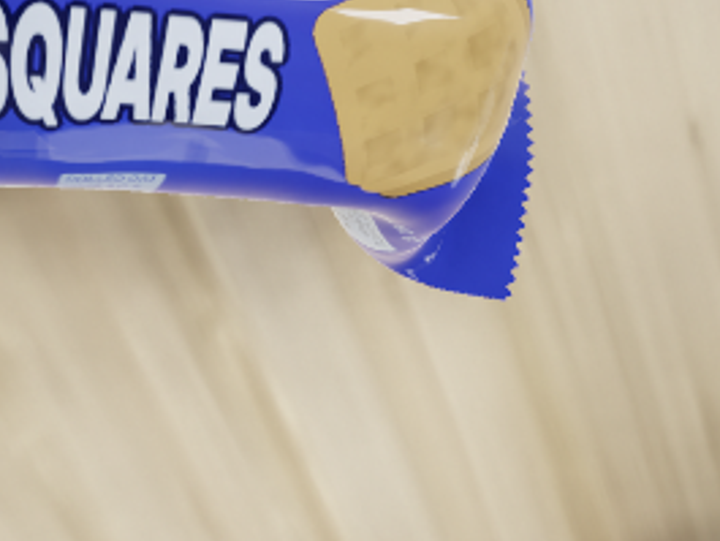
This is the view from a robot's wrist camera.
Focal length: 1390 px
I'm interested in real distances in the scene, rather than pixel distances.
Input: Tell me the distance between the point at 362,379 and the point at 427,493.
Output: Approx. 3.3 centimeters.
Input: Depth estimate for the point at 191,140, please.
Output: Approx. 17.1 centimeters.
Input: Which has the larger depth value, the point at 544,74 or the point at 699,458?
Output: The point at 699,458.
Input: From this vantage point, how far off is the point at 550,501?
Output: Approx. 30.3 centimeters.
